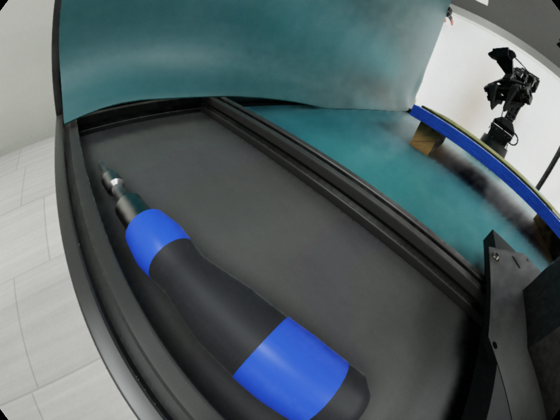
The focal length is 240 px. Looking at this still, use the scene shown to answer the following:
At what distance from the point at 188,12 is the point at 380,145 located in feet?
0.935

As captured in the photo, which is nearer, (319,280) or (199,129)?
(319,280)

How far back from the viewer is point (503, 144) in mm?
582

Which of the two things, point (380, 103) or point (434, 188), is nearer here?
point (434, 188)

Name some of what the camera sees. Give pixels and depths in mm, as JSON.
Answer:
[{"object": "board", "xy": [432, 130], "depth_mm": 330}, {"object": "cloth", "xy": [535, 192], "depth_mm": 221}, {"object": "screwdriver", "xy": [286, 365], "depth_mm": 51}]

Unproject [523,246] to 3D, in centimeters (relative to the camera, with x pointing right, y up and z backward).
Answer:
(37.3, -5.6, -22.3)

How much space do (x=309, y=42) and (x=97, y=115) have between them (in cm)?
30.1

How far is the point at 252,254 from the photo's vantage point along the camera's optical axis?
0.111 meters

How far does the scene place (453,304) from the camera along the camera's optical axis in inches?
4.49

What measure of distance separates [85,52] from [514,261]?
0.375 m

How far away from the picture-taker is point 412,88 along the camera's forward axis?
79.4 cm

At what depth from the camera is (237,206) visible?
0.134 metres

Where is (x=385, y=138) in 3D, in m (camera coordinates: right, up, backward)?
(0.171, 0.116, -0.344)

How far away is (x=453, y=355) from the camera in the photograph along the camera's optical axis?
8.6cm

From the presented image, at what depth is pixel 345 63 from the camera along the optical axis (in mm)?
387

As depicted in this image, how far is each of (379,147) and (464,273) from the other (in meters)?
0.222

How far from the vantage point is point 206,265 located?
7.3cm

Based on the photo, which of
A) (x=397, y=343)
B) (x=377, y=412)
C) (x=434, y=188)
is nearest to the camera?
(x=377, y=412)
